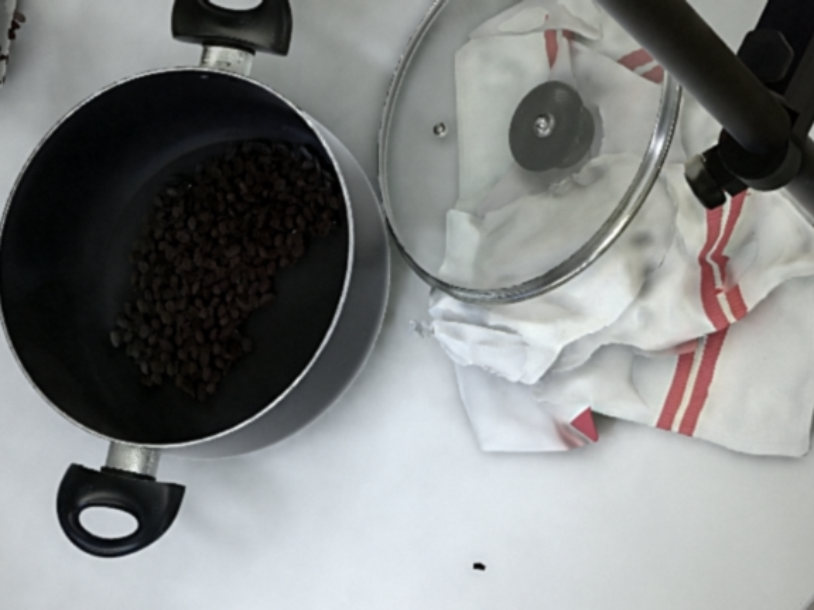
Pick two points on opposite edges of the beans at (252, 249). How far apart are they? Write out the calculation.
Real span: about 4.3 cm
Edge pixels: (232, 268), (281, 224)
Span in the image = sqrt((281 - 232)^2 + (268 - 224)^2) = 66 px
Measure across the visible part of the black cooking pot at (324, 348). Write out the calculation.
Real span: about 25.7 cm
Edge pixels: (1, 321), (381, 211)
Span in the image = sqrt((381 - 1)^2 + (321 - 211)^2) = 396 px
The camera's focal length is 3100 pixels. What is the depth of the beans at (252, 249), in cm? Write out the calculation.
Depth = focal length * real span / span in the image = 3100 * 4.3 / 66 = 202.0 cm
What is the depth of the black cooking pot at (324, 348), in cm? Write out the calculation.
Depth = focal length * real span / span in the image = 3100 * 25.7 / 396 = 201.2 cm
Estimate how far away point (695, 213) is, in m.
1.891
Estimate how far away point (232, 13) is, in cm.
195.3
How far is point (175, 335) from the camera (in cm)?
203.5
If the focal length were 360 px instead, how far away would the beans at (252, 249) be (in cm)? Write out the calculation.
Depth = focal length * real span / span in the image = 360 * 4.3 / 66 = 23.5 cm
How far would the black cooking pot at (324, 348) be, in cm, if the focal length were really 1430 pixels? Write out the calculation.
Depth = focal length * real span / span in the image = 1430 * 25.7 / 396 = 92.8 cm
